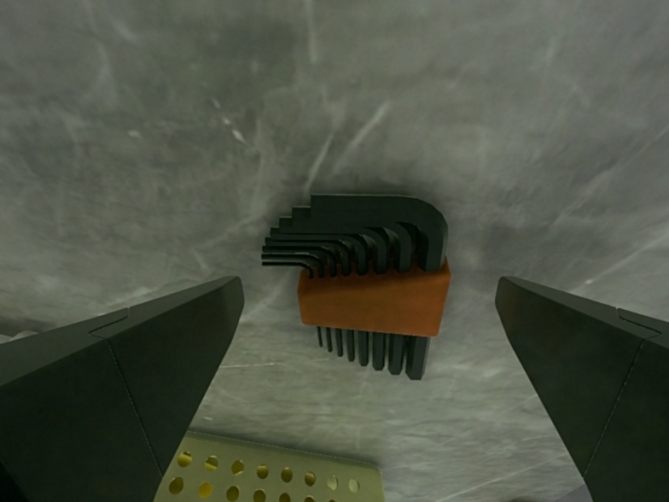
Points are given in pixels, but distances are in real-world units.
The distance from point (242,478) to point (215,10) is 8in.
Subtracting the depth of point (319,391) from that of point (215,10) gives -4in.
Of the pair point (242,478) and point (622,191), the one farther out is point (242,478).
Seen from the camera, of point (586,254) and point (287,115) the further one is point (586,254).
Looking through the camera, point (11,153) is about 4in away.
